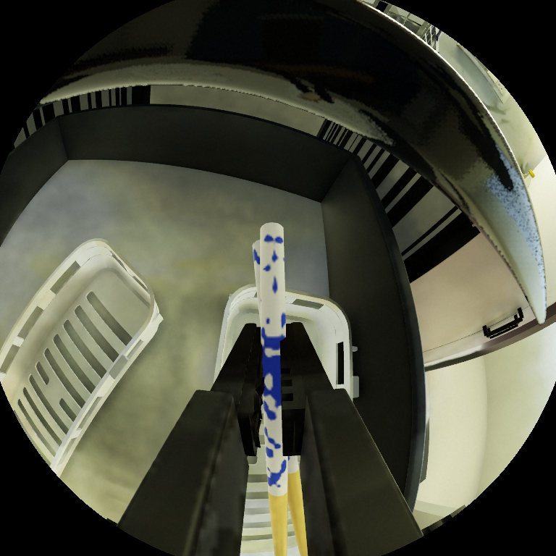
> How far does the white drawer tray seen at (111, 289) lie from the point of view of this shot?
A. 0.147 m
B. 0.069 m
A
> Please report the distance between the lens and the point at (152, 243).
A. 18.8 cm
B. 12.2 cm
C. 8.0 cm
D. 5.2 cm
A
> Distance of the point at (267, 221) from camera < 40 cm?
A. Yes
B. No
A
